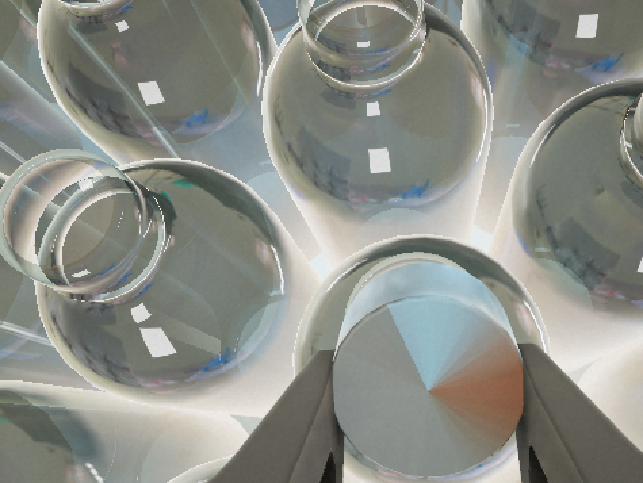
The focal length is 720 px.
The transparent bottle located at (x=632, y=160) or point (x=574, y=425), farther from camera?
(A) point (x=574, y=425)
(B) the transparent bottle located at (x=632, y=160)
(B) the transparent bottle located at (x=632, y=160)

Which of point (x=569, y=457) and point (x=370, y=305) is the camera farther from?
(A) point (x=370, y=305)
(B) point (x=569, y=457)
(A) point (x=370, y=305)

From the transparent bottle located at (x=632, y=160), how far is point (x=358, y=421)?
(A) 7.7 centimetres
(B) 28.6 centimetres
(C) 14.9 centimetres
(A) 7.7 centimetres

Tell me the distance between the camera and point (x=408, y=382).
(A) 2.1 centimetres
(B) 10.1 centimetres
(C) 4.6 centimetres
(D) 22.0 centimetres
(B) 10.1 centimetres

How far does point (x=358, y=421) lie from the point of view of this shot?
(A) 3.6 centimetres
(B) 10.3 centimetres
(C) 7.3 centimetres
(D) 5.1 centimetres
(B) 10.3 centimetres

